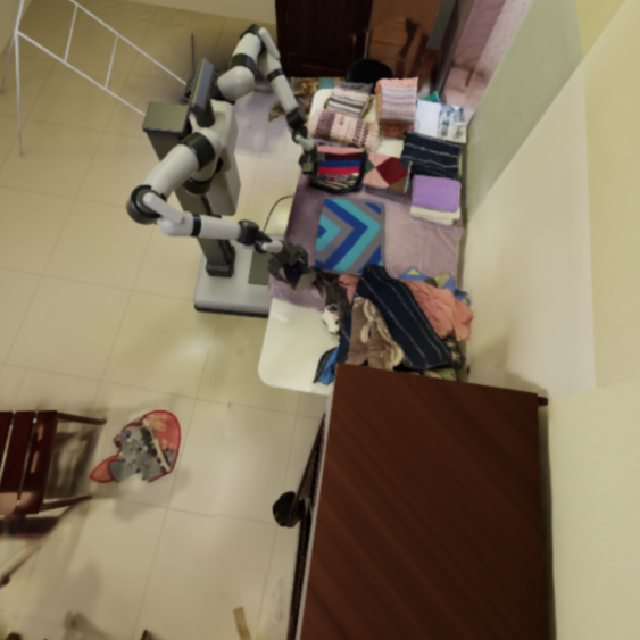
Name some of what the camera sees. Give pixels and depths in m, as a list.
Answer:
- salmon pink cloth (445,317): 1.484 m
- white cloth (434,114): 1.927 m

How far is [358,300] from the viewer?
57.38 inches

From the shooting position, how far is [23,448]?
1656 millimetres

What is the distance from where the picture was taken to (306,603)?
746 millimetres

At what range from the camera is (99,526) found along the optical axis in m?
1.981

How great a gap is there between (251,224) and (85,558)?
1832 millimetres

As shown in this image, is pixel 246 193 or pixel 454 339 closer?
pixel 454 339

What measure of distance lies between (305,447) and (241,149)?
195.2cm

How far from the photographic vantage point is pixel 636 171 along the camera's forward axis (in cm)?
78.2

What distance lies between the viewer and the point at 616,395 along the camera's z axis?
0.727m

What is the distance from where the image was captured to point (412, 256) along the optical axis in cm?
169.5

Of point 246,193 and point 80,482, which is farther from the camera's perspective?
point 246,193

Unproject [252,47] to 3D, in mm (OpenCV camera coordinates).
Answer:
(-222, -904, 1332)

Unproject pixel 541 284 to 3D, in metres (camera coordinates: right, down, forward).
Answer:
(0.577, -0.093, 1.058)

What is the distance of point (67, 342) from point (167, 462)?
879 mm

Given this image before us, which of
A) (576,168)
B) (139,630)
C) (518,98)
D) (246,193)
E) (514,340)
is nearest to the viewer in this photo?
(576,168)

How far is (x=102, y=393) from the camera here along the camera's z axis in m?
2.176

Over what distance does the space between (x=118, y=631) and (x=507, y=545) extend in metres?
1.917
